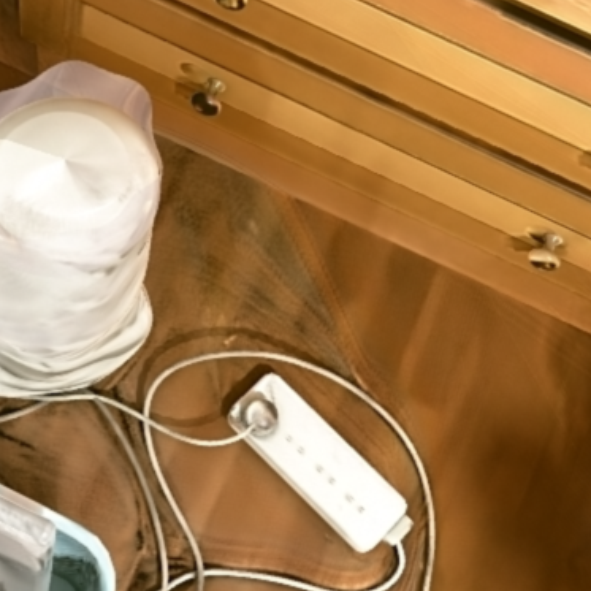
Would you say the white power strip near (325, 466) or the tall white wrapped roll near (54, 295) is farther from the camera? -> white power strip
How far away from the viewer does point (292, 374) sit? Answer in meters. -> 1.42
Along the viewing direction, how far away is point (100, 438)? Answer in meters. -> 1.36
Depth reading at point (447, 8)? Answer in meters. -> 1.03
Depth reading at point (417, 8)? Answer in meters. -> 1.04
